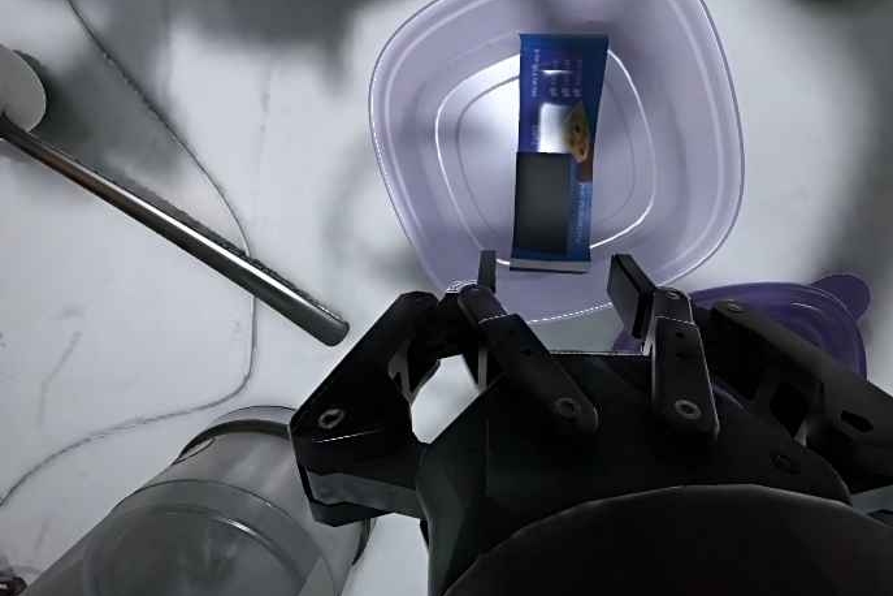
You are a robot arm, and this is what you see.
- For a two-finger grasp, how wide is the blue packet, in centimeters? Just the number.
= 4.4
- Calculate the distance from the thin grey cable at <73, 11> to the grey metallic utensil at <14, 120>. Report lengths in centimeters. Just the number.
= 7.4
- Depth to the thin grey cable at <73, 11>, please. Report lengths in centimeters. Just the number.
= 21.6
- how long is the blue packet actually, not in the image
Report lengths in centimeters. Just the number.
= 13.4
